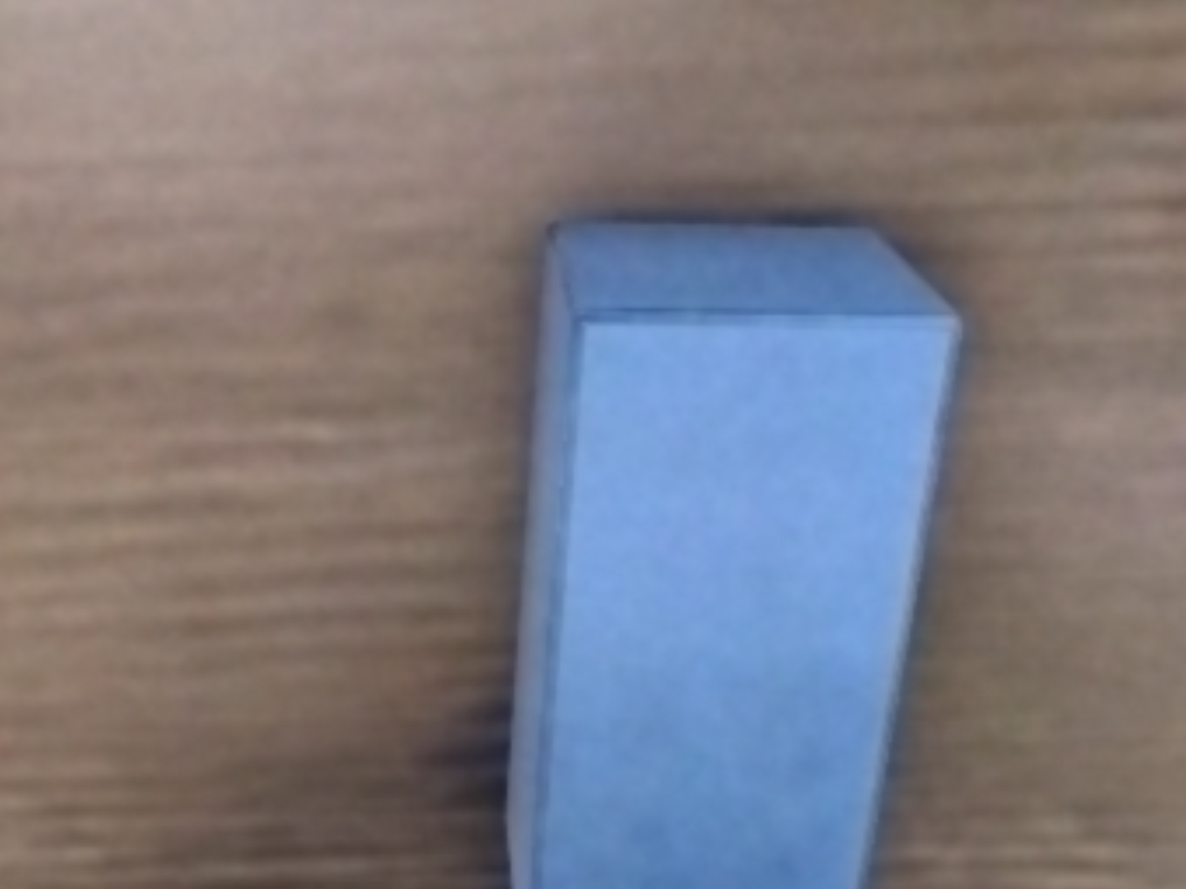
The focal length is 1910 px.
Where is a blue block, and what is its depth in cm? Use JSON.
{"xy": [666, 589], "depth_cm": 14.9}
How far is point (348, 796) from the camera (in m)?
0.191
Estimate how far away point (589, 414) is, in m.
0.143
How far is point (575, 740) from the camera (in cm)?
15.5
